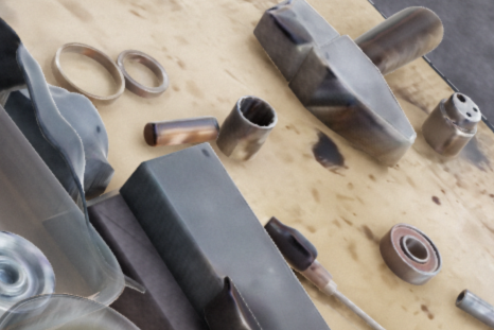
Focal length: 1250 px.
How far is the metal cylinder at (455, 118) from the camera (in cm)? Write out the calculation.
Physical size ≈ 4.4 cm
Edge pixels: (431, 148), (471, 100)
Apparent size = √((471 - 431)² + (148 - 100)²) = 62 px
Distance from the camera = focal length · physical size / apparent size = 1250 · 4.4 / 62 = 88.7 cm
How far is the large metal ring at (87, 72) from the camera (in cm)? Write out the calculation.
Physical size ≈ 4.6 cm
Edge pixels: (54, 54), (122, 92)
Apparent size = √((122 - 54)² + (92 - 54)²) = 78 px
Distance from the camera = focal length · physical size / apparent size = 1250 · 4.6 / 78 = 73.7 cm
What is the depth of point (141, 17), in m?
0.813
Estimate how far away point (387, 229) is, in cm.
79.5
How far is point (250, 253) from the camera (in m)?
0.628
